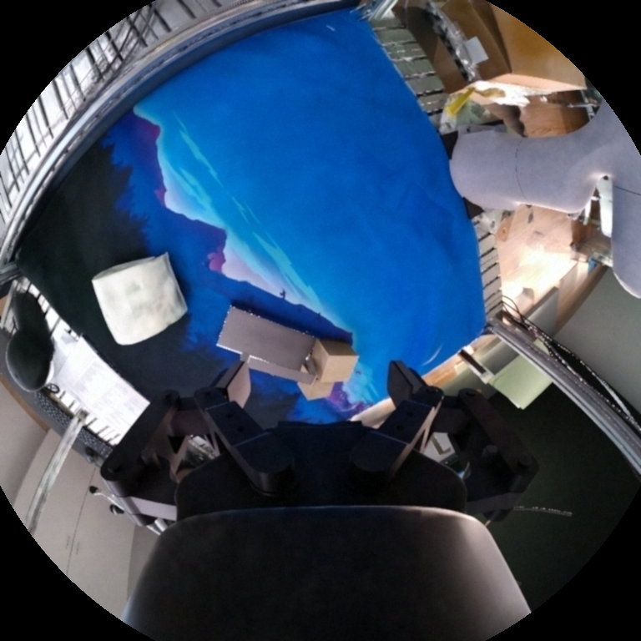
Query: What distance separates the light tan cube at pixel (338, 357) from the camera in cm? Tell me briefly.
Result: Looks like 41.8 cm.
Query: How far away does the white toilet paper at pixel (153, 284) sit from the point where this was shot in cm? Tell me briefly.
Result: Roughly 30.4 cm.
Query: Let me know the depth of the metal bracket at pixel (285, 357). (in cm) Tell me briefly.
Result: Roughly 46.8 cm.
